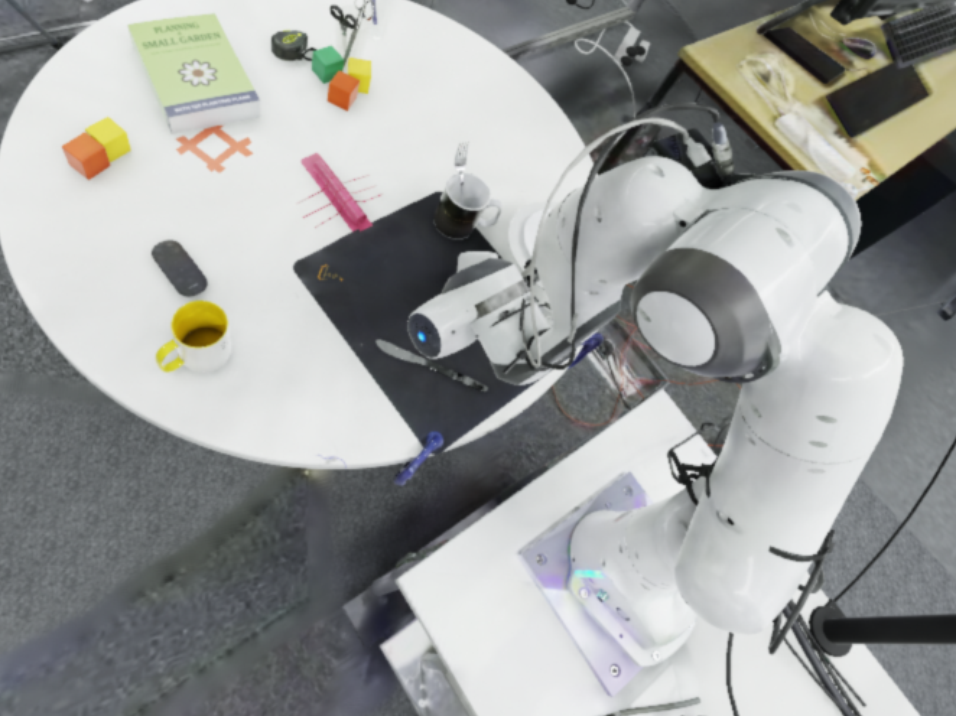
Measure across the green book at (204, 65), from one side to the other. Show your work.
True size: about 19.0 cm
Opposite edges: (151, 89), (235, 52)
Apparent size = sqrt((235 - 151)^2 + (89 - 52)^2) = 92 px
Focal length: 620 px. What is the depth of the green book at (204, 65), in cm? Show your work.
Depth = focal length * true size / apparent size = 620 * 19.0 / 92 = 128.0 cm
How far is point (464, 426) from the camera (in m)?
1.05
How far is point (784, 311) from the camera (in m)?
0.46
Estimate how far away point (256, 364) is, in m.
1.02
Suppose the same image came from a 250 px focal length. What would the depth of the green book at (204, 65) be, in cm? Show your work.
Depth = focal length * true size / apparent size = 250 * 19.0 / 92 = 51.6 cm
